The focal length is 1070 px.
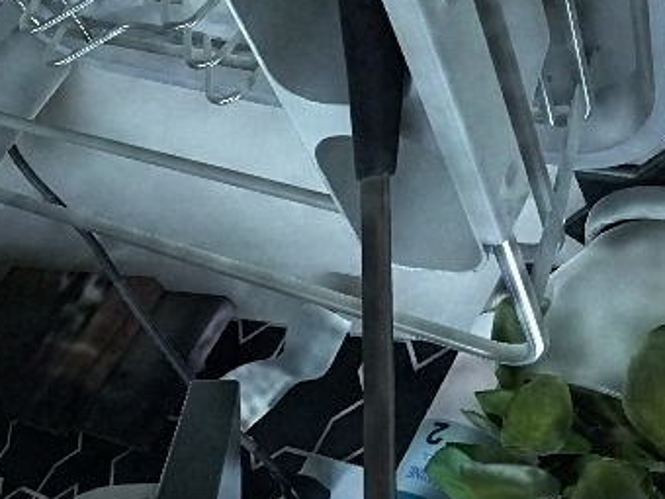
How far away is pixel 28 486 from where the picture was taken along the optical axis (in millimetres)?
1001

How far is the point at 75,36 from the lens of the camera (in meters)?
0.59

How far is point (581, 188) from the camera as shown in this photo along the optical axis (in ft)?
1.67

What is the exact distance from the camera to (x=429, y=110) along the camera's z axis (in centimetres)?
28.6

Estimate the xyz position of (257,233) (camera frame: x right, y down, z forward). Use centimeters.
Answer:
(-5.5, -1.1, 78.0)

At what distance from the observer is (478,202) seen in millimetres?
314

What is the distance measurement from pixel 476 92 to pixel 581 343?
0.589 feet

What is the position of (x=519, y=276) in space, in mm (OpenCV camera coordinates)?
(60, 9, 348)

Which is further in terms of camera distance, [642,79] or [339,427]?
[339,427]

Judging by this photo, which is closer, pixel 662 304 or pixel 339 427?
pixel 662 304

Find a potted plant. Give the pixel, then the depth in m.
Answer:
(636, 312), 0.433 m

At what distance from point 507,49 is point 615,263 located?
160 millimetres

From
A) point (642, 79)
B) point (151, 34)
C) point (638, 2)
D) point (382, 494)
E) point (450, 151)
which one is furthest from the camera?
point (151, 34)

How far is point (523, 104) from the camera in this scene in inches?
13.46

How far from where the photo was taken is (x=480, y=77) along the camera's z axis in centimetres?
29.0

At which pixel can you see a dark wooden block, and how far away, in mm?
(16, 341), 1082 mm

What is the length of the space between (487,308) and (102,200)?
1.324 feet

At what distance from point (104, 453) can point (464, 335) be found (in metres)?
0.61

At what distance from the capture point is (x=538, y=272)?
37.4 cm
